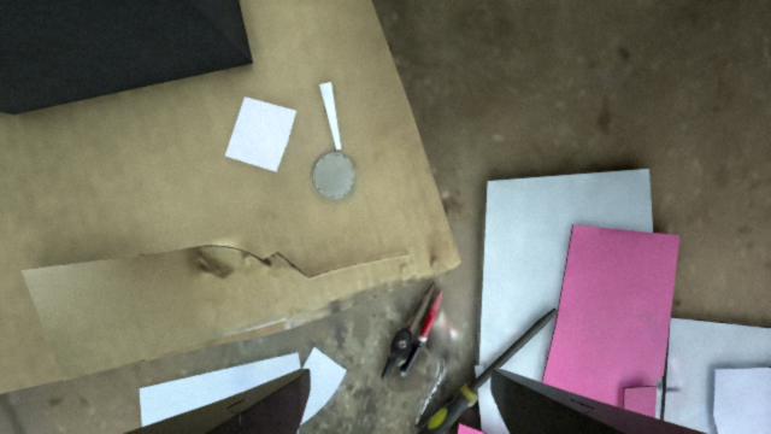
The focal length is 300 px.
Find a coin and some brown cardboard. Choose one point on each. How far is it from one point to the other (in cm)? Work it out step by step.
Coin: pixel (329, 174), depth: about 17.0 cm
Brown cardboard: pixel (199, 236), depth: about 17.6 cm
Gap in the image plane: about 8.6 cm
Depth gap = 17.6 - 17.0 = 0.6 cm
Total distance = sqrt(gap in the image plane^2 + depth gap^2) = sqrt(8.6^2 + 0.6^2) = 8.6 cm
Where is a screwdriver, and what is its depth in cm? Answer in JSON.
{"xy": [464, 394], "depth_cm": 20.1}
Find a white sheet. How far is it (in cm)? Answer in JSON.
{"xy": [604, 199], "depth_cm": 19.9}
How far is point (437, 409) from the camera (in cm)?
21.7
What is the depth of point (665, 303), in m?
0.203
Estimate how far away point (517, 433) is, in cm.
10.4
